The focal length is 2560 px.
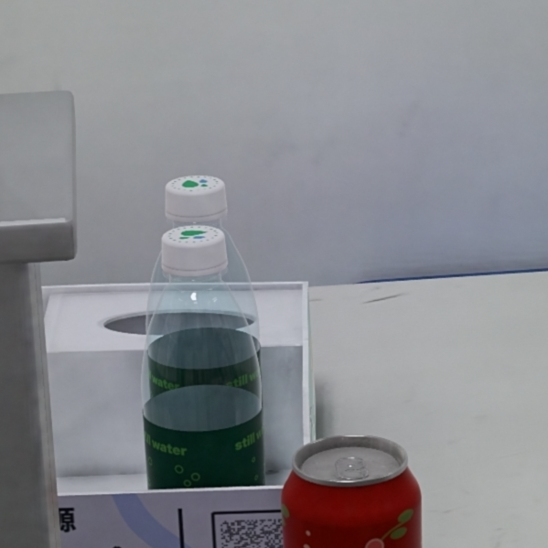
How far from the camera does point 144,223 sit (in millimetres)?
1880

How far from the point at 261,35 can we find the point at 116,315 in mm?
404

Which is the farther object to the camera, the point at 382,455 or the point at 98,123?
the point at 98,123

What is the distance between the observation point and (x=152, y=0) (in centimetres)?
182.5

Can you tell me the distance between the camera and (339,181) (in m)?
1.881

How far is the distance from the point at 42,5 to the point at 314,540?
742 mm

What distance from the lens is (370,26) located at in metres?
1.844

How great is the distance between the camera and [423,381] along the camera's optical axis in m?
1.581

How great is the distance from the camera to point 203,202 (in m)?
1.333

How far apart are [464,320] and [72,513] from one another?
48.5 centimetres

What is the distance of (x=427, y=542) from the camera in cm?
136.7

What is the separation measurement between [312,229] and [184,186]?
55.5 centimetres

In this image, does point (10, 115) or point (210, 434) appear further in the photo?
point (210, 434)

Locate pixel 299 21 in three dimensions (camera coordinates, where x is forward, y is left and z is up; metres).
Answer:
(1.839, -0.018, 0.181)

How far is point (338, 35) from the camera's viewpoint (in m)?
1.844

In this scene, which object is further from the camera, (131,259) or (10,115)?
(131,259)

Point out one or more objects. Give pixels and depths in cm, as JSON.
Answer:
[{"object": "red drink can", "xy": [353, 482], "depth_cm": 116.4}]

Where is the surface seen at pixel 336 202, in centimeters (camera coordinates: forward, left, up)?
(188.6, -4.6, 5.3)
